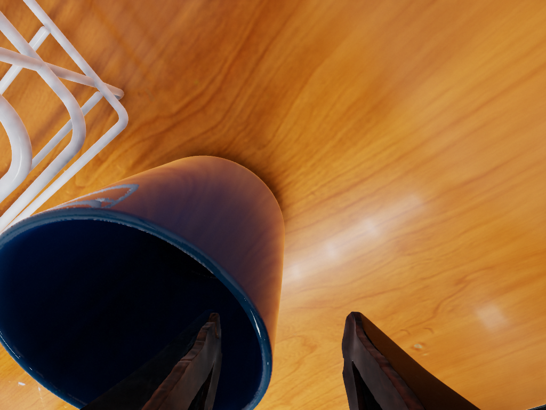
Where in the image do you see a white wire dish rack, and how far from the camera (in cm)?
[11, 126], 6.1 cm

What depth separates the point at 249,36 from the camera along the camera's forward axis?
0.389 feet

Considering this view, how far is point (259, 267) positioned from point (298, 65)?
0.10 m

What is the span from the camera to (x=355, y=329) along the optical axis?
0.08 m

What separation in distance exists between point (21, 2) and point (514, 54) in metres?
0.23

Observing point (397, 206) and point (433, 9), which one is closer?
point (433, 9)

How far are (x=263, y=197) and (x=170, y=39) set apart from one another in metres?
0.09

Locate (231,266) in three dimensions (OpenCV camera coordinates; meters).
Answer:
(-0.011, 0.016, 0.066)

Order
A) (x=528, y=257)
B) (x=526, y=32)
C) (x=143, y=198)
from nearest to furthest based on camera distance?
(x=143, y=198) → (x=526, y=32) → (x=528, y=257)

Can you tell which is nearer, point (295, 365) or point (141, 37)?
point (141, 37)

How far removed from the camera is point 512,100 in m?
0.12

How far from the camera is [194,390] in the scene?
6.0 cm

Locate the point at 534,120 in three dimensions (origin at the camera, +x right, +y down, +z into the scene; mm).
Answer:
(118, -38, 118)

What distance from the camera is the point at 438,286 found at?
6.13 inches

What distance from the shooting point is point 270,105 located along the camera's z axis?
129 millimetres

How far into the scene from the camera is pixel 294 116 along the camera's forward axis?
0.13m

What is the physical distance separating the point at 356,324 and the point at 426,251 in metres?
0.09

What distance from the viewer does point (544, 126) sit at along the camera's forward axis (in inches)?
4.65
